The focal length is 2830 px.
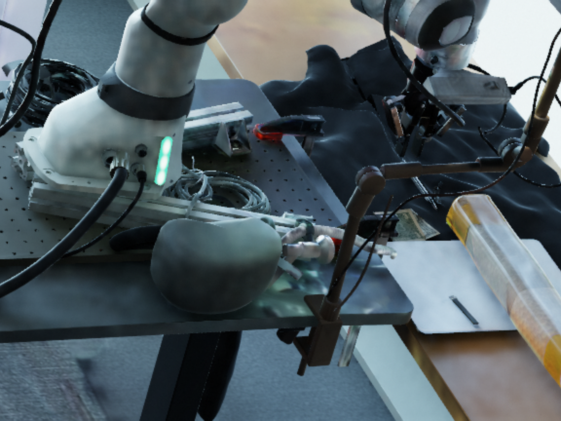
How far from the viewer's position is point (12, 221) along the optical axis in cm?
383.0

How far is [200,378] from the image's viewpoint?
419.3 centimetres

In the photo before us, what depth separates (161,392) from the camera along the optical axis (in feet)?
13.868

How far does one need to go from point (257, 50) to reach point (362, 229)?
0.681 meters

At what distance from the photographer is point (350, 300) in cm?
390.2

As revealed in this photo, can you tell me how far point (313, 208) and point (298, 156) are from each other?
161mm

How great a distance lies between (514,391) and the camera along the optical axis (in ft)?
13.015

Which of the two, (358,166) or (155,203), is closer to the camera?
(155,203)

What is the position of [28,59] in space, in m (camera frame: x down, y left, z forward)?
(-0.213, 0.357, 4.016)

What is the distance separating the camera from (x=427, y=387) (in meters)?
5.225

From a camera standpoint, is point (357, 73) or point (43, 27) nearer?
point (43, 27)

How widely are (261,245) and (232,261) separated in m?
0.061

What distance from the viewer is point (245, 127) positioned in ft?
13.563

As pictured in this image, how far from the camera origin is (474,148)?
175.90 inches

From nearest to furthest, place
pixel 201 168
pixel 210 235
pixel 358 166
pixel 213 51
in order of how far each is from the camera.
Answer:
pixel 210 235 → pixel 201 168 → pixel 358 166 → pixel 213 51

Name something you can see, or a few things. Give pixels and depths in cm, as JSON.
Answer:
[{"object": "long wrapped package", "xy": [543, 325], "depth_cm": 399.6}]

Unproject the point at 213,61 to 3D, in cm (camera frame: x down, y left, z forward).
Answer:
(-31.7, 14.2, 604.4)

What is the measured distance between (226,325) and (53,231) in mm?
270
